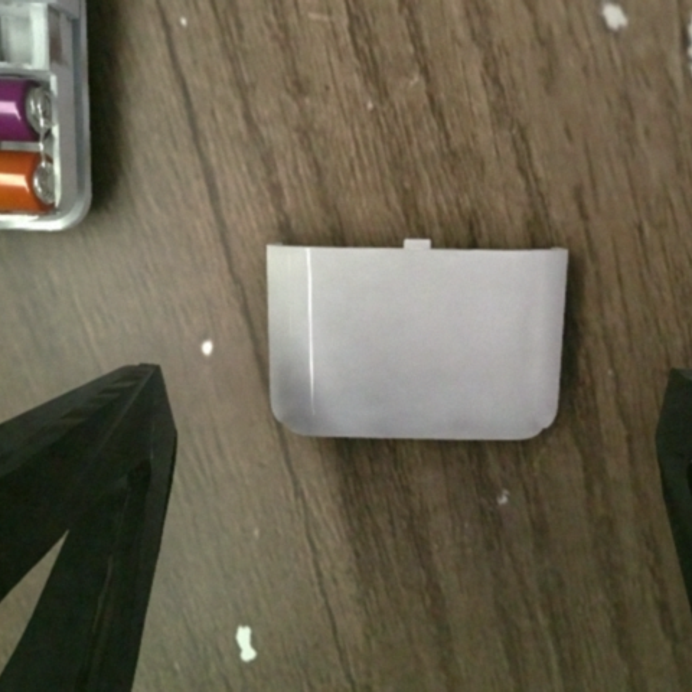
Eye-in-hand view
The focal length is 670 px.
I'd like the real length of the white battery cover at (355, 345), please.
5.3 centimetres
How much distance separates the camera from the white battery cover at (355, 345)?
11.9 centimetres
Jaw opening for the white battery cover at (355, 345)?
3.6 centimetres
